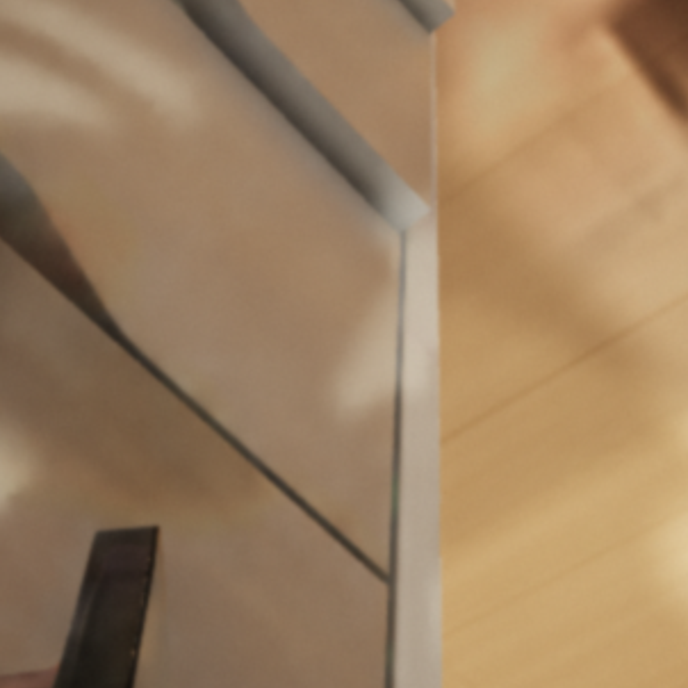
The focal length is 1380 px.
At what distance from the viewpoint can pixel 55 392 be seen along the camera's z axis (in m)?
0.244

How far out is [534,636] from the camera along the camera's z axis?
3.246 feet

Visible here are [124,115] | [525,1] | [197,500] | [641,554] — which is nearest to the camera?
[197,500]

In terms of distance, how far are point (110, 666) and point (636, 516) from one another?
0.832 metres

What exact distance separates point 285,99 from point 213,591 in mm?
198

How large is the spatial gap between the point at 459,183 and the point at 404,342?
42.0cm

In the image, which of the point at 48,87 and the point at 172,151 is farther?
the point at 172,151

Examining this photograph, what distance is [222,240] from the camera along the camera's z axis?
1.080 feet

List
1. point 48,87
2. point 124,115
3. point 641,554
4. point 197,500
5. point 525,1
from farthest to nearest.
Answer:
point 641,554 → point 525,1 → point 124,115 → point 48,87 → point 197,500

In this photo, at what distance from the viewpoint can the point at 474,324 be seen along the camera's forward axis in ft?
2.766

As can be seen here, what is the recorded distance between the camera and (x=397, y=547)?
31.4cm

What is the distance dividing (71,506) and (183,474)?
0.115 ft

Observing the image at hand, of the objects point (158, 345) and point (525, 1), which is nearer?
point (158, 345)

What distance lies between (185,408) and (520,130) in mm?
528

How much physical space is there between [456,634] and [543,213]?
343 millimetres

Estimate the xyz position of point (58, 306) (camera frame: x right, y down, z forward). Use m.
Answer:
(-0.054, -0.007, 0.259)

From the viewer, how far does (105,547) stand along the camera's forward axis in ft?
0.481

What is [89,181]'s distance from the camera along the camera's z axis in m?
0.295

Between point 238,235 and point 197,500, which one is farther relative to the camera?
point 238,235

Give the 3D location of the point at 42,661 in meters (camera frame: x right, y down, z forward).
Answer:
(-0.045, 0.047, 0.205)

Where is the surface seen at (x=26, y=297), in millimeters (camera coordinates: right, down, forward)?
(-59, -9, 253)

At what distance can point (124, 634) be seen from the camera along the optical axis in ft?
0.420

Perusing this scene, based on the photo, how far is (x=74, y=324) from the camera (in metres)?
0.260
